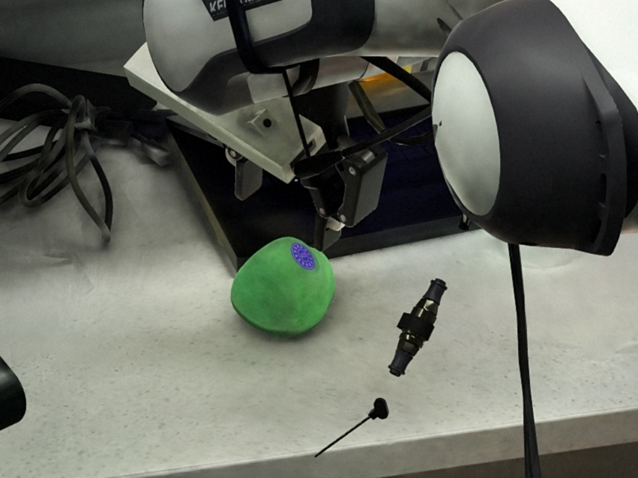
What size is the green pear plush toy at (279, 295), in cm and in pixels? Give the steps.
Physical size ≈ 7.0 cm
Edges: (260, 330), (307, 245)
Apparent size = √((307 − 260)² + (330 − 245)²) = 97 px
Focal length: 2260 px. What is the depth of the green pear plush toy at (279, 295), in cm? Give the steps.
Distance = focal length × physical size / apparent size = 2260 × 7.0 / 97 = 163.1 cm
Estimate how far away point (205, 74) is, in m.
1.242
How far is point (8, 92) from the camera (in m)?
1.925
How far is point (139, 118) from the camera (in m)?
1.885
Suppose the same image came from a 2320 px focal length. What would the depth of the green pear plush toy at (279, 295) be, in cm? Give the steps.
Distance = focal length × physical size / apparent size = 2320 × 7.0 / 97 = 167.4 cm
